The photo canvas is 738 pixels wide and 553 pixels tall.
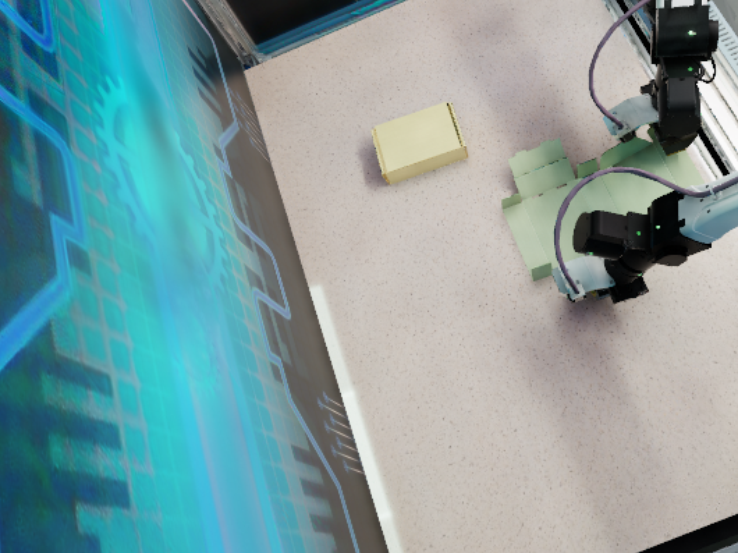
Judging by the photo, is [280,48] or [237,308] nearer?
[237,308]

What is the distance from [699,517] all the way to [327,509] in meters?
0.52

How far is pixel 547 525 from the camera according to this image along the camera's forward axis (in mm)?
1116

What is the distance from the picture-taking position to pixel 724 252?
3.862 ft

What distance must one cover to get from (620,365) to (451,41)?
2.310 ft

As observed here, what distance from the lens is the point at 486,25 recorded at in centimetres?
145.4

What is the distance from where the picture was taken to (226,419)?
0.81 metres

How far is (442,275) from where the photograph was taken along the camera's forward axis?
4.261 ft

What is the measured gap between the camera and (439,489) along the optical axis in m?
1.18

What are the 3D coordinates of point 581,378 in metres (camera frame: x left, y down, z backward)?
(-0.329, 0.158, -1.174)

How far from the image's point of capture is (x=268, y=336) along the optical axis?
104.5 cm

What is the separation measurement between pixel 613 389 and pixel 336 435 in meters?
0.43

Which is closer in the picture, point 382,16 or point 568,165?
point 568,165

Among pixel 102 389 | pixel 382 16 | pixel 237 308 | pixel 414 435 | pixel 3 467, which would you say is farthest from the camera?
pixel 382 16

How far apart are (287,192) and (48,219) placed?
82.8 cm

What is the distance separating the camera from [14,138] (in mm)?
629

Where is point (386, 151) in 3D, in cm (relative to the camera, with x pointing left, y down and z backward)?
(-3.2, -22.5, -136.7)
